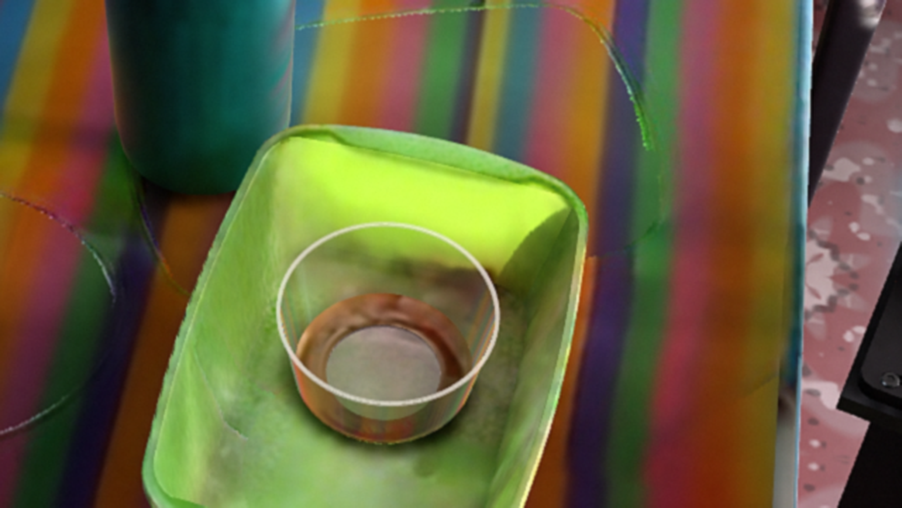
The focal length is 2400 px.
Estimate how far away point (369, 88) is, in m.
1.337
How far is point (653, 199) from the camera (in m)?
1.303
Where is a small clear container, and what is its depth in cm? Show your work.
Pixel: (368, 289)
Edges: (358, 224), (428, 434)
Size in the image = √((428 - 358)² + (434 - 224)²) = 221 px
Real size ≈ 11.2 cm
Distance = focal length × real size / size in the image = 2400 × 11.2 / 221 = 121.6 cm
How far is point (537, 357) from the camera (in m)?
1.190
